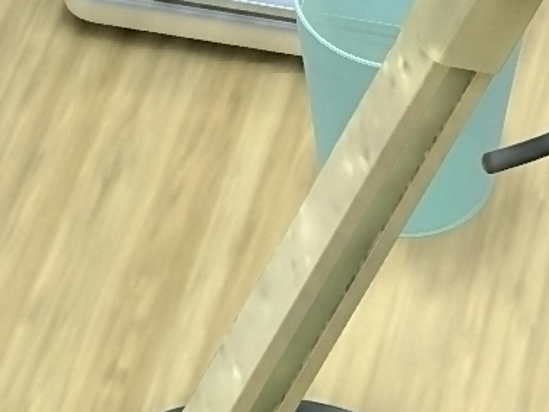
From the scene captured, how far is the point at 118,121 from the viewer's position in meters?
1.035

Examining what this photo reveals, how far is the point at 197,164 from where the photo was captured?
3.345 feet

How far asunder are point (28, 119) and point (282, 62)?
92mm

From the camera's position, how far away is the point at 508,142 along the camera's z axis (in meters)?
1.026

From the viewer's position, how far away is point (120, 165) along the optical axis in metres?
1.020

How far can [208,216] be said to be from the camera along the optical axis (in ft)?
3.286

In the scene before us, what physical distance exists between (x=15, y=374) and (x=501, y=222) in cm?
17.0

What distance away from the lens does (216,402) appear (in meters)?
0.776

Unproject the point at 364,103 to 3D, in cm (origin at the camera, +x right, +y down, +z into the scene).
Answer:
(2.2, -2.6, 75.1)

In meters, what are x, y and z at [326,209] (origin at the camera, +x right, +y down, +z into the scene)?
(0.013, 0.001, 0.756)

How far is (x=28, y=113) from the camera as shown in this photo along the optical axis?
3.408 feet

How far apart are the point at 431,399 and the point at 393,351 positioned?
2.4 cm

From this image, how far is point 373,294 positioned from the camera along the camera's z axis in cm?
97.5

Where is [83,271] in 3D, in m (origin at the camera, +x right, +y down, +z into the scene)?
(-0.062, 0.021, 0.984)

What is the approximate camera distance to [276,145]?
1.026m
